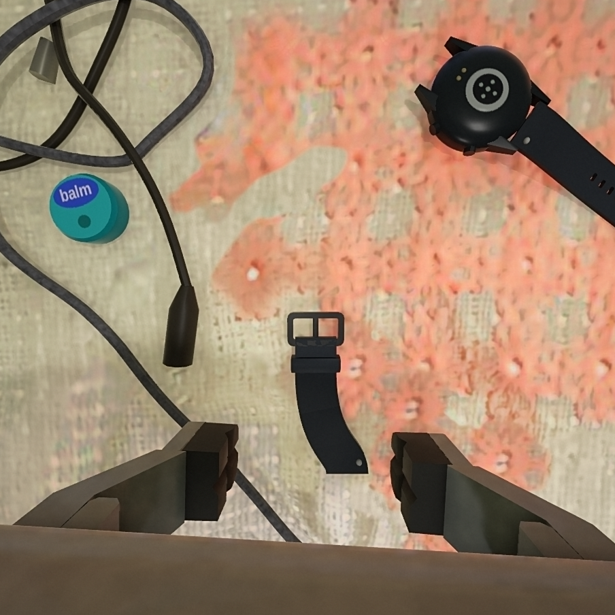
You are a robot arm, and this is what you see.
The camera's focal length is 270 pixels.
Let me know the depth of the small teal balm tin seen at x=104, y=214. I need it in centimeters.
12.5 centimeters
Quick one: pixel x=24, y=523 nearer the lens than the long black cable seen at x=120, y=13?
Yep
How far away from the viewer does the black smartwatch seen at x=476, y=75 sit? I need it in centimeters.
11.7 centimeters
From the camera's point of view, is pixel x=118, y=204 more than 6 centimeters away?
Yep
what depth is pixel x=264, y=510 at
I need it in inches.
5.8 inches
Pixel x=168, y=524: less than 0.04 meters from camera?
Nope
